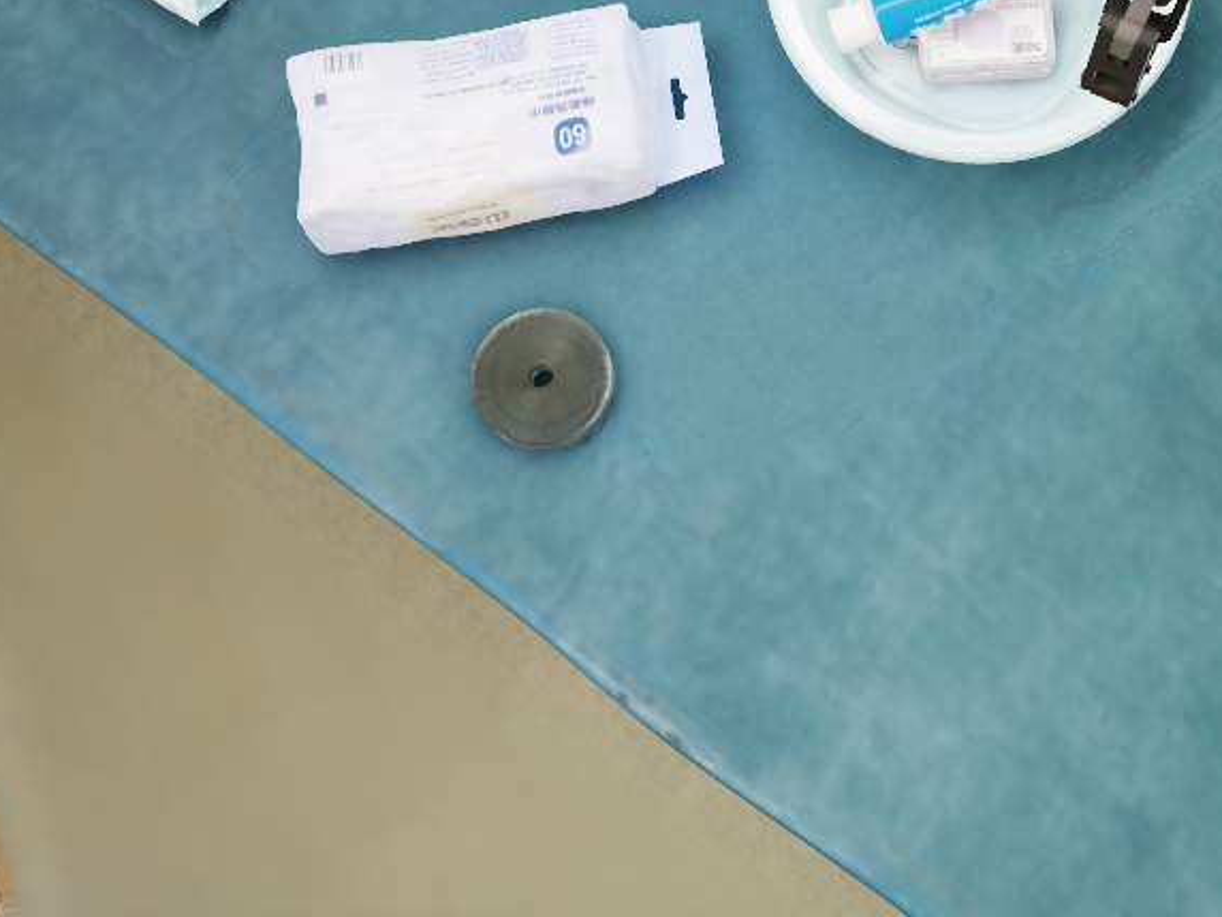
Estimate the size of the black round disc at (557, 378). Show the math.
True size ≈ 8.8 cm
Edges: (472, 378), (613, 378)
Size in pixels = 613 − 472 = 141 px
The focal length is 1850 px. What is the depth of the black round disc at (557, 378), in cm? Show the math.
Depth = focal length × true size / size in pixels = 1850 × 8.8 / 141 = 115.5 cm
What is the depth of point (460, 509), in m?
1.146
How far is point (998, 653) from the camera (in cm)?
110.6
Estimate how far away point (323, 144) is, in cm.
112.9
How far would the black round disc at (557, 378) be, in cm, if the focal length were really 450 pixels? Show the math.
Depth = focal length × true size / size in pixels = 450 × 8.8 / 141 = 28.1 cm
